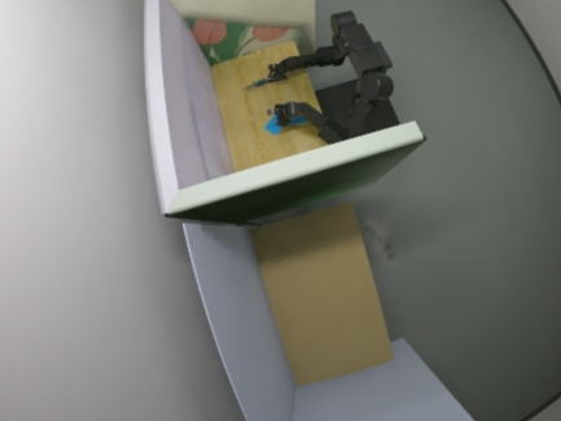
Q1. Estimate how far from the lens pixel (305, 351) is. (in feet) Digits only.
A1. 5.0

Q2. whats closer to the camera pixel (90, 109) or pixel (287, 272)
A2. pixel (90, 109)

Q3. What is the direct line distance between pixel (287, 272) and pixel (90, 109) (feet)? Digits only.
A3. 4.0

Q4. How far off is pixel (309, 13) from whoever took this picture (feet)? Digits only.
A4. 4.6

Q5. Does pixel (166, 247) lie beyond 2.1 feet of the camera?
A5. Yes.

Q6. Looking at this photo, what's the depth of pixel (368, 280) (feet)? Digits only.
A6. 5.0

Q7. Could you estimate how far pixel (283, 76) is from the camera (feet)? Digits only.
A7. 5.1

